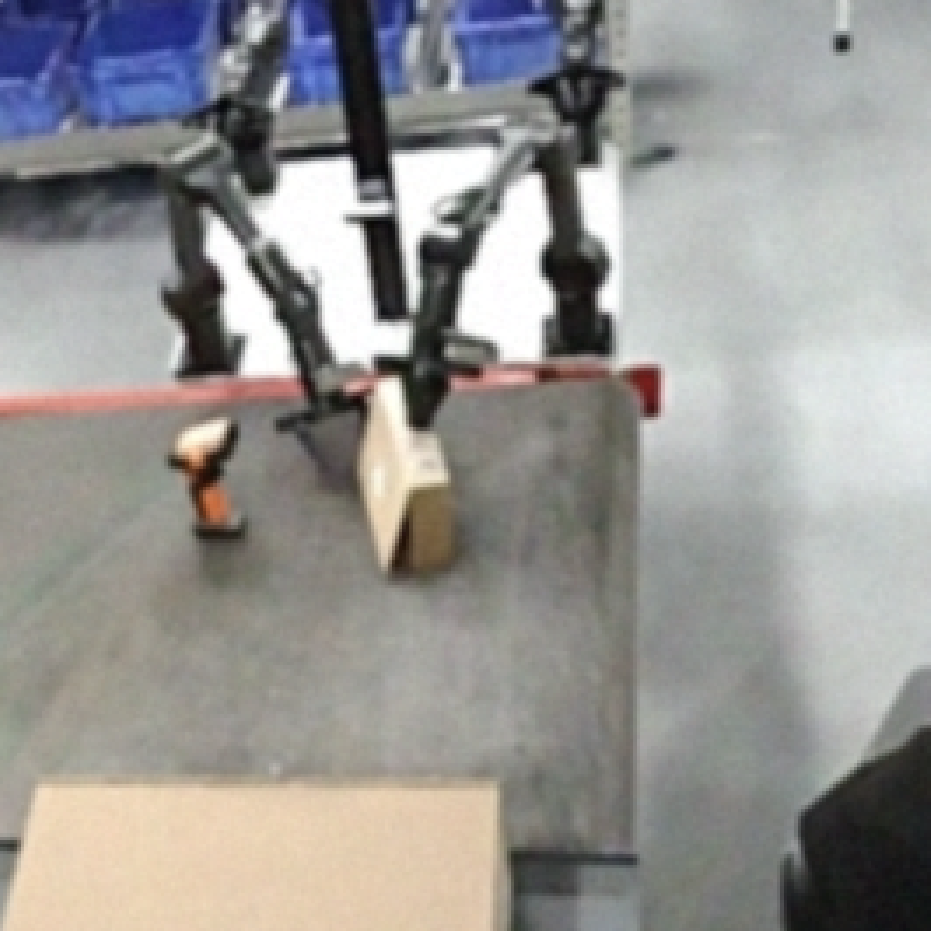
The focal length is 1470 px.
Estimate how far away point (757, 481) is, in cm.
311.2
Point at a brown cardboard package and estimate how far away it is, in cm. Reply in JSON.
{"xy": [407, 481], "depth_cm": 186.0}
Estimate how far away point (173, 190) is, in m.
2.095
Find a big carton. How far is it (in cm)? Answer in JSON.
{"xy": [295, 911], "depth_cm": 138.0}
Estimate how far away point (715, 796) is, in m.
2.594
